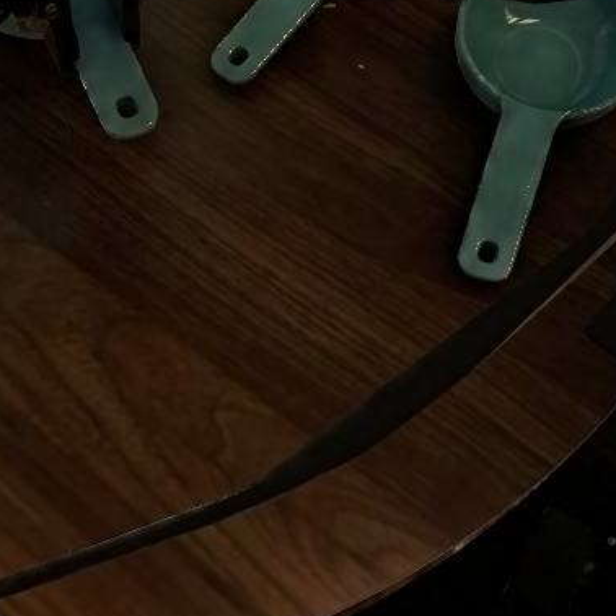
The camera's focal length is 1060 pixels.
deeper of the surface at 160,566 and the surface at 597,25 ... the surface at 597,25
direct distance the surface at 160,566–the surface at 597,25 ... 303 mm
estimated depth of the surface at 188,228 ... 421 mm
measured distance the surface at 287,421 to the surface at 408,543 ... 60 mm
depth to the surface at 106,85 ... 382 mm
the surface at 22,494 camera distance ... 362 mm
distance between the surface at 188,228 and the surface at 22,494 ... 123 mm
